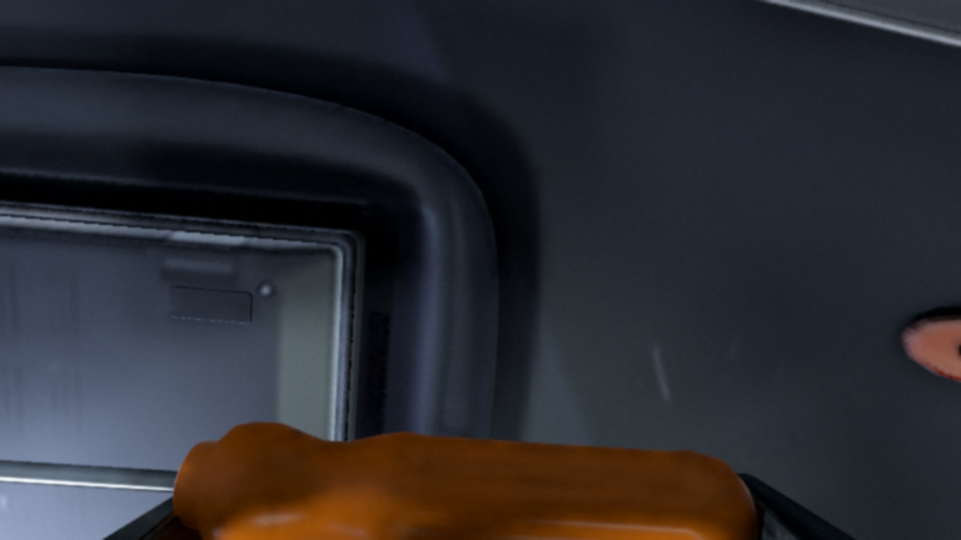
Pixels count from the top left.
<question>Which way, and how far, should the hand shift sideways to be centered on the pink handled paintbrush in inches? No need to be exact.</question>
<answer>Taken left-right from the claw, the pink handled paintbrush is located 6 in to the right.</answer>
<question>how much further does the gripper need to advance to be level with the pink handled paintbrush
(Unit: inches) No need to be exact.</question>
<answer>The axial distance from the jaws to the pink handled paintbrush is 3 in.</answer>
